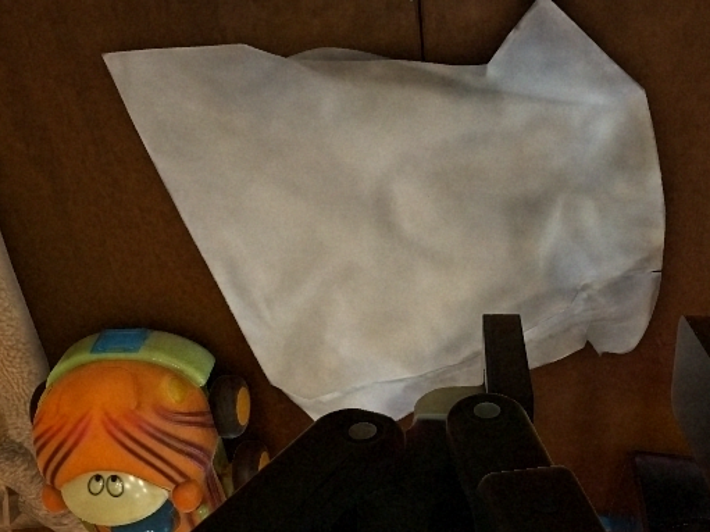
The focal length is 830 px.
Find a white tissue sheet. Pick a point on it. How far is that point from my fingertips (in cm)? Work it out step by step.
Where the fingertips would meet: at (595, 357), depth ≈ 17.1 cm
White tissue sheet: at (336, 200), depth ≈ 33.7 cm
Ahead = object depth − fingertip depth = 33.7 − 17.1 = 16.6 cm
Right of the fingertips ≈ -7.4 cm
Down from the fingertips ≈ -5.2 cm
Total distance = √(ahead² + right² + down²) = √(16.6² + (-7.4)² + (-5.2)²) = 18.9 cm
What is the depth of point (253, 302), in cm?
37.3
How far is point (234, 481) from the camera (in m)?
0.403
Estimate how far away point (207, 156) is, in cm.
33.0
